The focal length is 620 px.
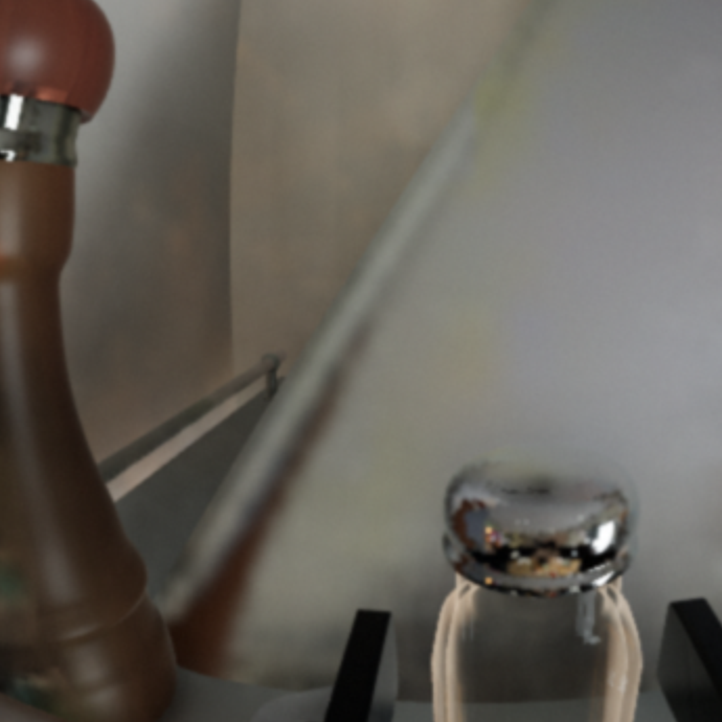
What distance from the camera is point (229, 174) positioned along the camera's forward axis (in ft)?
1.827

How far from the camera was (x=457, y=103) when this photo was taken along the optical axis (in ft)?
1.670

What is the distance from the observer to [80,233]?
34.7 cm

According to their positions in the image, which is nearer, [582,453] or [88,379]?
[582,453]

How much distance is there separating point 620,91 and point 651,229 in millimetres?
64

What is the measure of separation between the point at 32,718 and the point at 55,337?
0.096 metres

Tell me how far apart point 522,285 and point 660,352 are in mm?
52

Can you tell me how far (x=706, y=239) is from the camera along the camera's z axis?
19.5 cm

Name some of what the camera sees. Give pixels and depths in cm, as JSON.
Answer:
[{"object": "brown wooden pepper mill", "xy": [78, 605], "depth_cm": 14.7}]

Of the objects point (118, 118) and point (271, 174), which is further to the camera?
point (271, 174)

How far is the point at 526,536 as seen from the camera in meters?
0.095

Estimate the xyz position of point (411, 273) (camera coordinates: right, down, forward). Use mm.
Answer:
(17, -30, 212)

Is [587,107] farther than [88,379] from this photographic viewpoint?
No

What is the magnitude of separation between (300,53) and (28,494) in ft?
1.633

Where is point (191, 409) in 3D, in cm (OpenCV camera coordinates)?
(-10.0, 3.1, 36.5)

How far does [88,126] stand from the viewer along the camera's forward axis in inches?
13.32

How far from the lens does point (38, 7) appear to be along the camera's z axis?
116 mm

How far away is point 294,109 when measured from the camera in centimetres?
53.9
